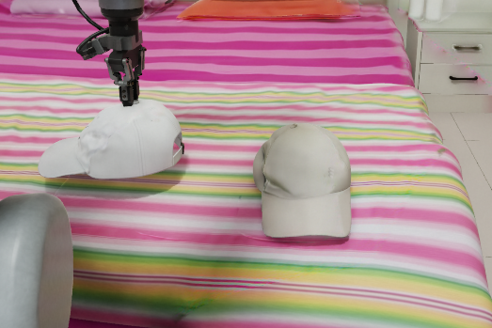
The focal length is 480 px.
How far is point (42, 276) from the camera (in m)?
0.380
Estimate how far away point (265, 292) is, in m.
0.712
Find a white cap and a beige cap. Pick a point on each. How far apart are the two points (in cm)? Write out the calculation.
White cap: pixel (125, 133), depth ≈ 83.0 cm
Beige cap: pixel (304, 159), depth ≈ 82.5 cm
Gap in the image plane ≈ 31.1 cm
Depth gap = 83.0 - 82.5 = 0.5 cm
Total distance = sqrt(gap in the image plane^2 + depth gap^2) = sqrt(31.1^2 + 0.5^2) = 31.1 cm
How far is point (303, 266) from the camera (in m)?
0.733
